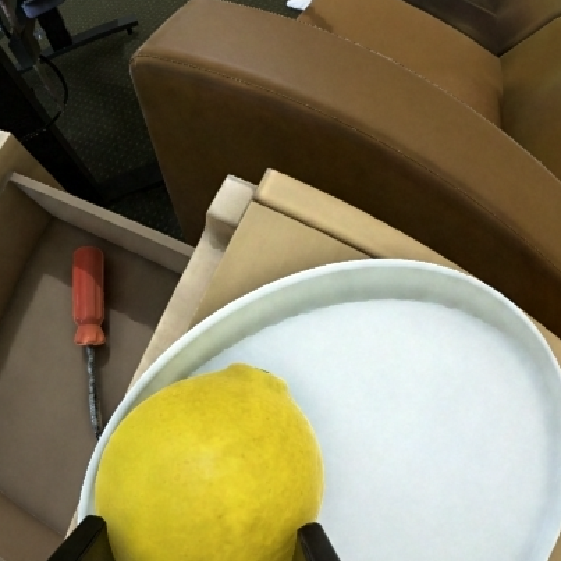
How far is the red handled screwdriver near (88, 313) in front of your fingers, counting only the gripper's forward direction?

Roughly 8.1 inches.

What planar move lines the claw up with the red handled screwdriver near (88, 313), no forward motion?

4.8 inches to the left, 3.4 inches up.

